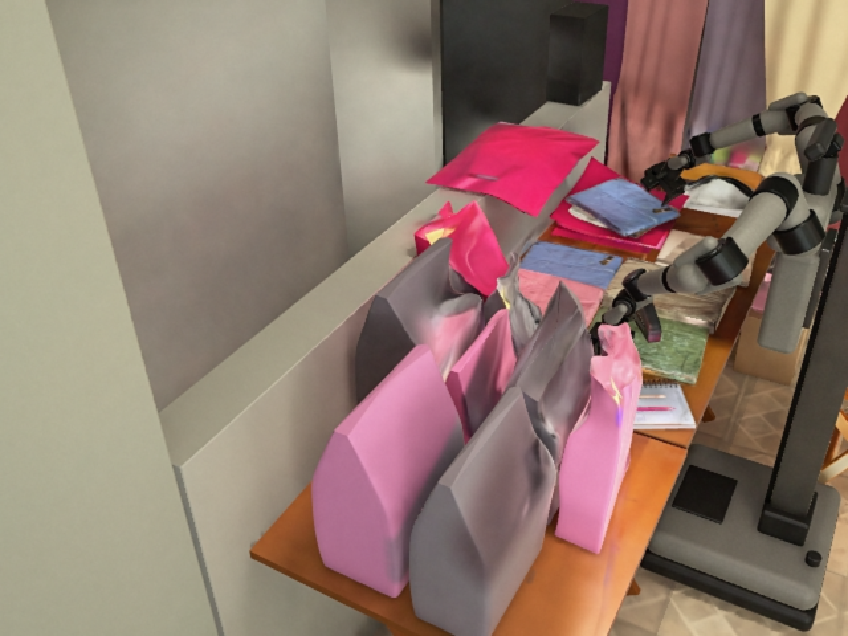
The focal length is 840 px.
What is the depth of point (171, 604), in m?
1.53
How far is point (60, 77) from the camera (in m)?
1.05
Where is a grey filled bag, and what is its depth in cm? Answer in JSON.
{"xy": [504, 457], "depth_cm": 143.0}
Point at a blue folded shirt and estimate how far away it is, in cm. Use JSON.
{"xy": [630, 217], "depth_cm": 272.3}
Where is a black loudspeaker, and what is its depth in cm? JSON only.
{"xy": [584, 31], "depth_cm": 266.9}
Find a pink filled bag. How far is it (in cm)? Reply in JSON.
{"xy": [592, 480], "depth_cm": 158.7}
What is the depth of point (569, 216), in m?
2.78
